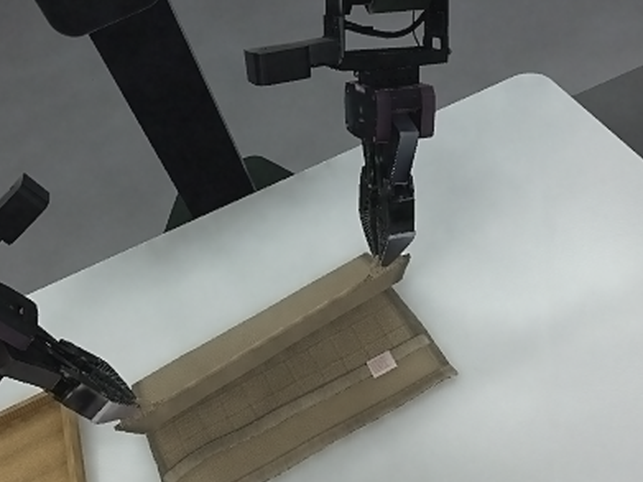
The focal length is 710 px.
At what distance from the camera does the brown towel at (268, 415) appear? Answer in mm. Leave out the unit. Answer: 772
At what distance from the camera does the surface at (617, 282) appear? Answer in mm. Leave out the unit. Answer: 784
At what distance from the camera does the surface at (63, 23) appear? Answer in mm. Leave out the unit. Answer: 998
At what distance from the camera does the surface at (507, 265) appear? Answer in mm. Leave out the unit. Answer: 835
